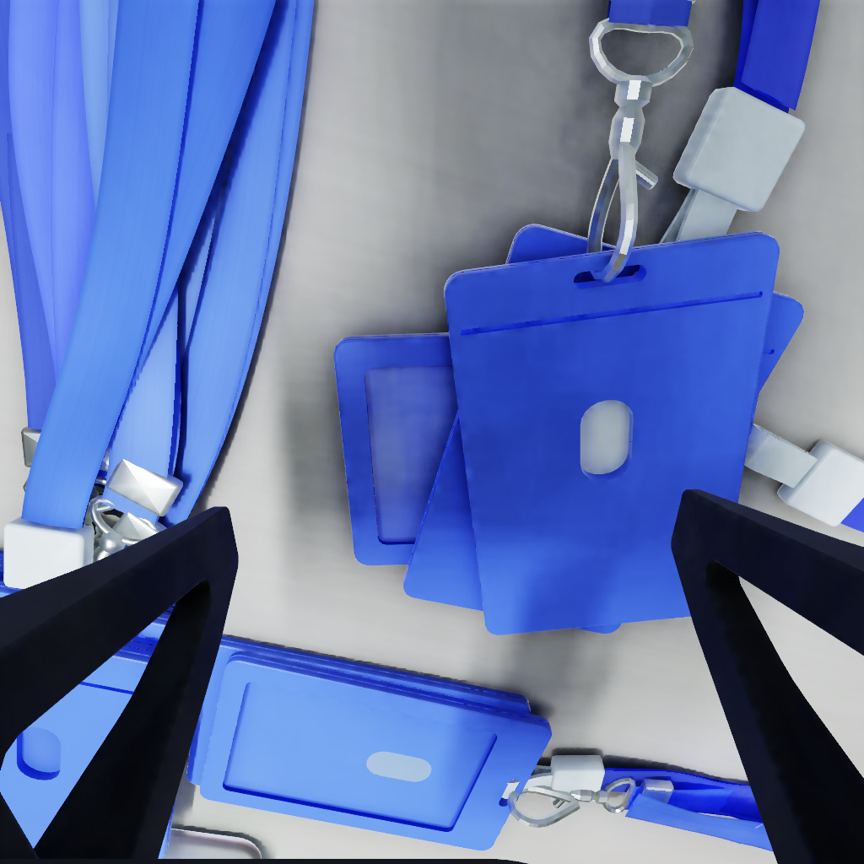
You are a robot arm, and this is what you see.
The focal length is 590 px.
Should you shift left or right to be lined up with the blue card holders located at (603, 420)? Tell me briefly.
My answer: right.
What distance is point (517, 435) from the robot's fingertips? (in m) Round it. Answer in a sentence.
That's about 0.03 m.
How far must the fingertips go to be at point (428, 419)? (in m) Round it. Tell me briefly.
Looks like 0.05 m.
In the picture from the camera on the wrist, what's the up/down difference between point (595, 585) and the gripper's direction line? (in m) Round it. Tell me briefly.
Should be 0.05 m down.
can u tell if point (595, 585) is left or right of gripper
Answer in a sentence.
Pretty sure it's right.
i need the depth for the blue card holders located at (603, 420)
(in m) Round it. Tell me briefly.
0.14 m from the camera.
